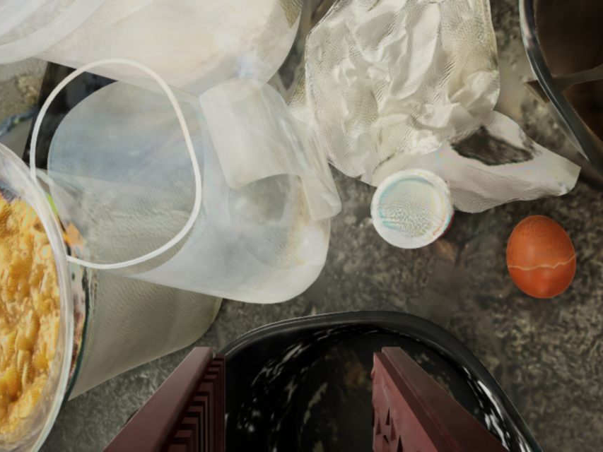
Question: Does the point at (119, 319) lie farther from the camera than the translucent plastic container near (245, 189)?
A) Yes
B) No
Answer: A

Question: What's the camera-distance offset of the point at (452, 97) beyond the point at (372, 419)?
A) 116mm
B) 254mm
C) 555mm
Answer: B

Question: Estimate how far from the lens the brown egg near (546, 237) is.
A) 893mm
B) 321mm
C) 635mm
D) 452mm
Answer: B

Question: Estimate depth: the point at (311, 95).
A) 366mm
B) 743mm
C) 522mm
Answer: A

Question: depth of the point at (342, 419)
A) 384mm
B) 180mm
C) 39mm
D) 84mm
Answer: A

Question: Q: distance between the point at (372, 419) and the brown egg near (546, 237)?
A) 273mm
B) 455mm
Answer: A

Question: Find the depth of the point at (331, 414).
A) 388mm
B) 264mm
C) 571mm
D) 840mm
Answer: A

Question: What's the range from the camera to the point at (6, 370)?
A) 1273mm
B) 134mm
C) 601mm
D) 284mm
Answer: D

